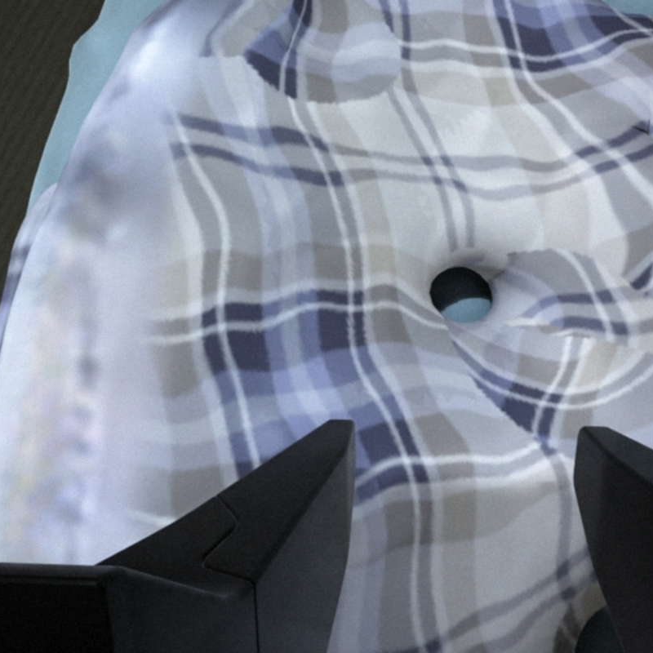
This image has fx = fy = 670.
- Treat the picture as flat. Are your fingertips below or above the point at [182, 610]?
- above
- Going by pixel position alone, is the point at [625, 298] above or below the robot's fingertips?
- above
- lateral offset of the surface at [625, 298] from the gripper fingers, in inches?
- right 1.7 inches
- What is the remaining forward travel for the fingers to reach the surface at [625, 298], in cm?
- 6.2 centimeters
